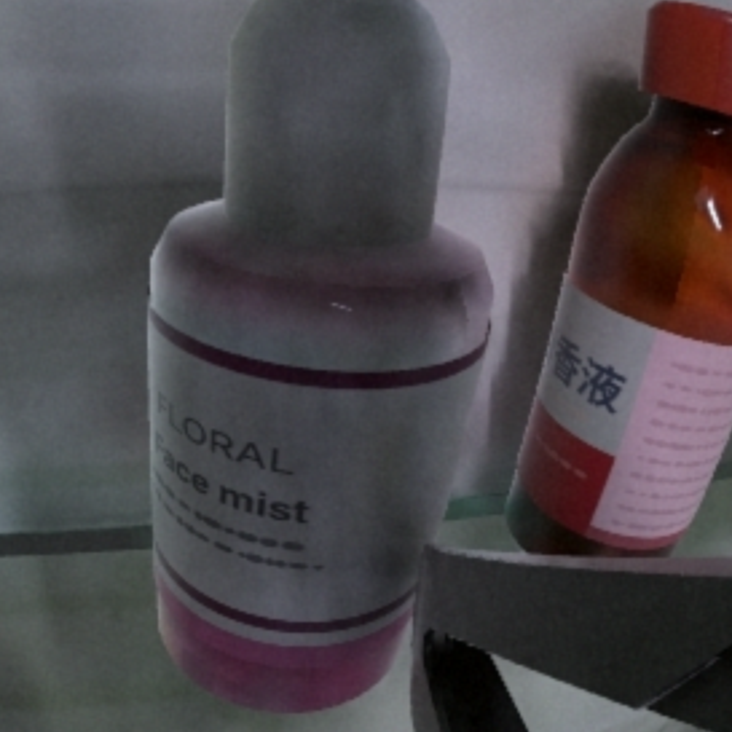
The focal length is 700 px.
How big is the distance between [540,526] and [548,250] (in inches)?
2.26

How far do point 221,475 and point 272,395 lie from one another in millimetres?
13

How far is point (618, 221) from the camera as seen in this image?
10.7 cm

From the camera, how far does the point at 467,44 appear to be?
121mm

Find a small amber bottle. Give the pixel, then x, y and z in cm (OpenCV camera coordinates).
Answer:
(650, 325), at (4.6, -0.7, 10.6)

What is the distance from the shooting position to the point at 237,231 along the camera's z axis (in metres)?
0.073

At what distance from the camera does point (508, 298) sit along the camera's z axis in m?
0.149

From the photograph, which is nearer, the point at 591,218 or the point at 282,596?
the point at 282,596

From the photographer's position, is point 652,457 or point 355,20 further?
point 652,457

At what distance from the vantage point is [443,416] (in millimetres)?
77

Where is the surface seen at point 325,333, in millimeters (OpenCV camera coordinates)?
(-4, -3, 66)

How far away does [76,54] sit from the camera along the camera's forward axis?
0.098 m

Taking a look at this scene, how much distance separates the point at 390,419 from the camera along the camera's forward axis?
7.2cm

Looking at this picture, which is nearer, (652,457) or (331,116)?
(331,116)

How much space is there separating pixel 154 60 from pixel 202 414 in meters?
0.065

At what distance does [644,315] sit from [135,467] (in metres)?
0.101

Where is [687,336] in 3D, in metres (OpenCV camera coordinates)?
(0.052, -0.005, 0.104)

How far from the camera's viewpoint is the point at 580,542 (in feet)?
0.410
